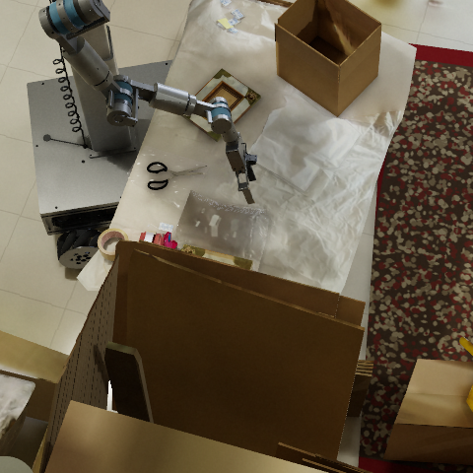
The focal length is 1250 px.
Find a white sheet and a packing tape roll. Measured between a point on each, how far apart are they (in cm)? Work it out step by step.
White sheet: pixel (297, 136), depth ≈ 418.9 cm
Packing tape roll: pixel (102, 238), depth ≈ 404.9 cm
Offset in the image plane ≈ 72.8 cm
Depth offset = 418.9 - 404.9 = 14.0 cm
Distance = √(offset in the image plane² + depth offset²) = √(72.8² + 14.0²) = 74.1 cm
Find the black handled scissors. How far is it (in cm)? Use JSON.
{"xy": [166, 168], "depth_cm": 416.7}
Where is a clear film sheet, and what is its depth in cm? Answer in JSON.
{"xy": [174, 187], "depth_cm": 414.5}
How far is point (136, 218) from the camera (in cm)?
410.8
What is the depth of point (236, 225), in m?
4.04
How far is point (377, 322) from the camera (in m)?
4.42
